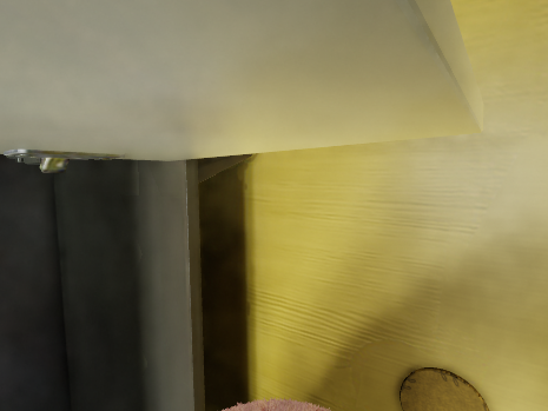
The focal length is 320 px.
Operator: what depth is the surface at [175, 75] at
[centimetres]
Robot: Maybe 6.6 cm.
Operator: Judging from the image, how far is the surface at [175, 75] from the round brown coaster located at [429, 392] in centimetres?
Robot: Straight line: 36.4 cm.
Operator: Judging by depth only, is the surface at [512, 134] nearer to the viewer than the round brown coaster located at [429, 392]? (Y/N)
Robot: Y
